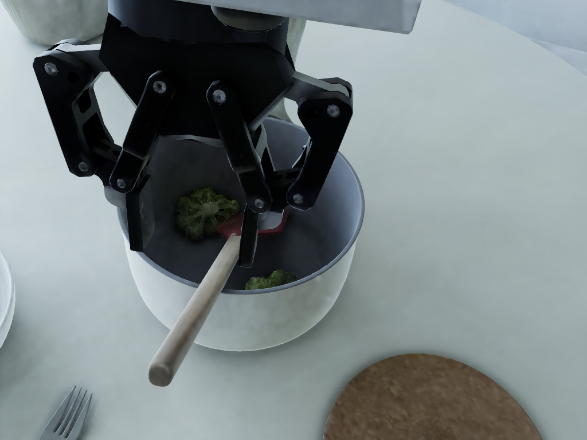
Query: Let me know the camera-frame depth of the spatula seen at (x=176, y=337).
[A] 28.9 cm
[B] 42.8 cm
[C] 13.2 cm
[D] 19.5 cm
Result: [A]
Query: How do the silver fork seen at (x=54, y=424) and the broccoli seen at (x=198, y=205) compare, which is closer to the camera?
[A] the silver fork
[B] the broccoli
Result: [A]
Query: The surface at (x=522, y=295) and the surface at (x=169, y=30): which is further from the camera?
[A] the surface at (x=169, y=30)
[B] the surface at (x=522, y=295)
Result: [B]
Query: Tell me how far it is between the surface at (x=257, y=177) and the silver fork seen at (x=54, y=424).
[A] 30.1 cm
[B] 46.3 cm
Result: [A]
